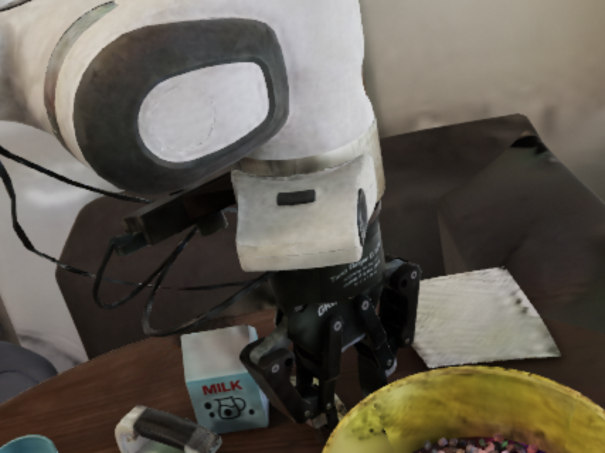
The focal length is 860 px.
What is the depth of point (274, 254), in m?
0.44
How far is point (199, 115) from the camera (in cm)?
41.0
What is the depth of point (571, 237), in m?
1.27
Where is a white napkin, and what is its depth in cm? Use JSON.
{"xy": [481, 323], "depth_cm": 67.7}
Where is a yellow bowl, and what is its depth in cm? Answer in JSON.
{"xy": [414, 398], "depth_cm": 54.3}
